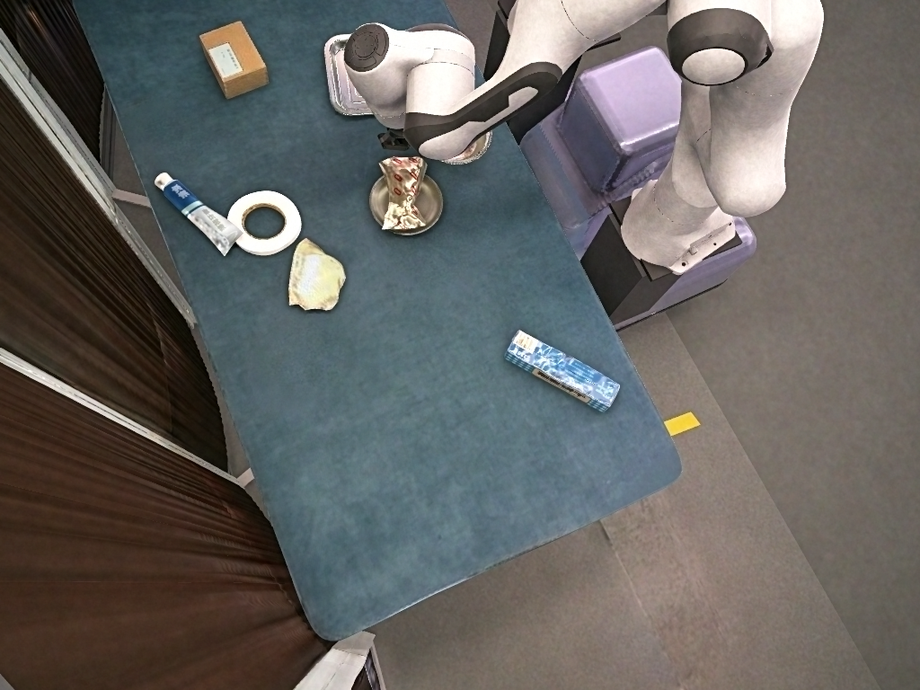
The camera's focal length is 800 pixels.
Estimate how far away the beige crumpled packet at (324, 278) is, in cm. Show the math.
Real size ≈ 9.4 cm
Edges: (291, 269), (343, 284)
Size in the image = sqrt((343 - 291)^2 + (284 - 269)^2) = 54 px
Depth = focal length * real size / size in the image = 800 * 9.4 / 54 = 139.3 cm
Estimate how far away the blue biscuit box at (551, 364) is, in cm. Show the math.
Real size ≈ 20.2 cm
Edges: (510, 342), (614, 399)
Size in the image = sqrt((614 - 510)^2 + (399 - 342)^2) = 119 px
Depth = focal length * real size / size in the image = 800 * 20.2 / 119 = 135.8 cm
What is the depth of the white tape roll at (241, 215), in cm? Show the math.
Real size ≈ 10.5 cm
Edges: (241, 231), (297, 211)
Size in the image = sqrt((297 - 241)^2 + (231 - 211)^2) = 59 px
Depth = focal length * real size / size in the image = 800 * 10.5 / 59 = 142.4 cm
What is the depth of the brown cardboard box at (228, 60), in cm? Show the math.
Real size ≈ 9.1 cm
Edges: (212, 69), (255, 48)
Size in the image = sqrt((255 - 212)^2 + (69 - 48)^2) = 48 px
Depth = focal length * real size / size in the image = 800 * 9.1 / 48 = 151.7 cm
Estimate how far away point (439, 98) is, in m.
1.077
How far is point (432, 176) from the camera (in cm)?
150.9
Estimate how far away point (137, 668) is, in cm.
45.4
